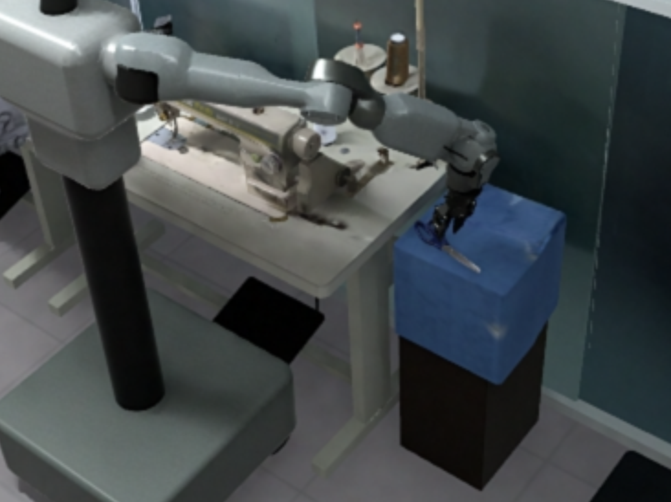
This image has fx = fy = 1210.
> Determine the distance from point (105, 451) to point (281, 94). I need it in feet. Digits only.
3.8
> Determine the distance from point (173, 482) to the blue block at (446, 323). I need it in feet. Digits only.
2.4
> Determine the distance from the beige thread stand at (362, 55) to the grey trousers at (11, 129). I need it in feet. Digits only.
3.0
